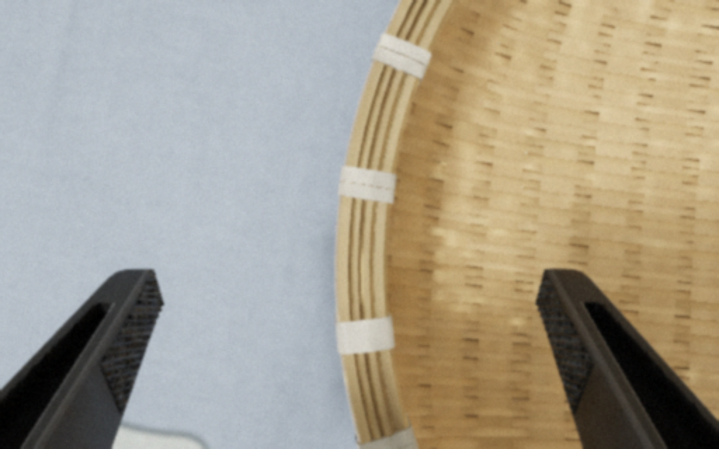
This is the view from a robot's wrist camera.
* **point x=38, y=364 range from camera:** 8.3 centimeters.
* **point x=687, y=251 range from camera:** 19.8 centimeters.
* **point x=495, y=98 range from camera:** 18.5 centimeters.
